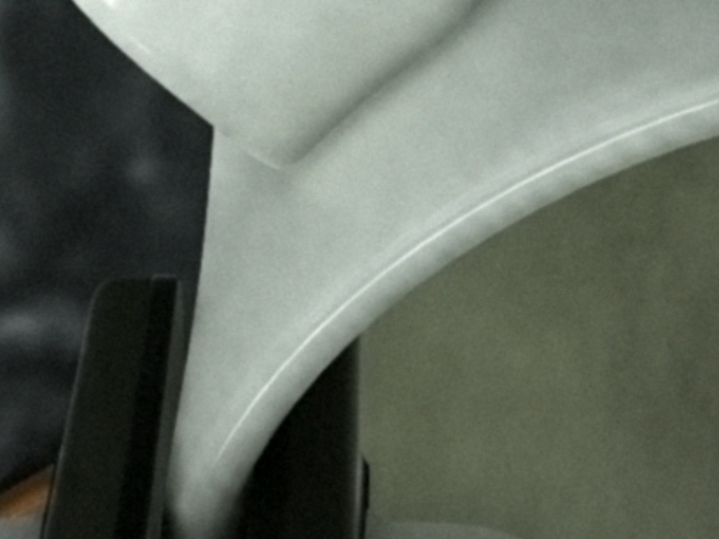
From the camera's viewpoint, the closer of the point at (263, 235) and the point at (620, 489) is the point at (263, 235).
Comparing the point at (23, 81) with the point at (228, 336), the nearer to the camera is the point at (228, 336).
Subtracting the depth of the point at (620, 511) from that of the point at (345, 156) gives -7 cm.
